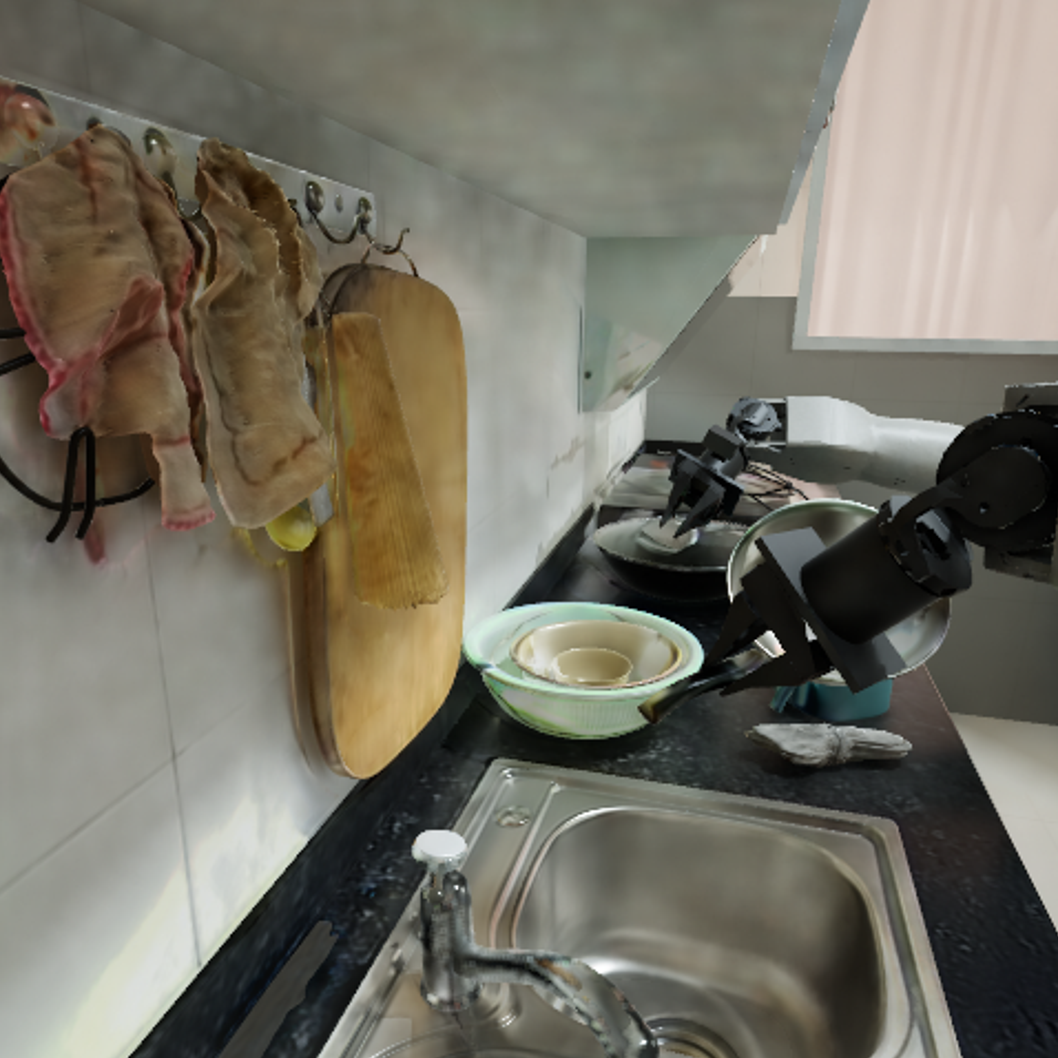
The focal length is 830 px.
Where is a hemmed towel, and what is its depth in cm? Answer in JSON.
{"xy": [96, 229], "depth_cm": 32.2}
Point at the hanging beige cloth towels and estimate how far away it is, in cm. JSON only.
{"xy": [262, 395], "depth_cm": 42.3}
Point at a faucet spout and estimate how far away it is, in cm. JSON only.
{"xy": [530, 968], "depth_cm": 45.5}
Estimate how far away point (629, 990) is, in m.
0.82
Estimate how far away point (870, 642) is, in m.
0.48
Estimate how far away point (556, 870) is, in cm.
79.0
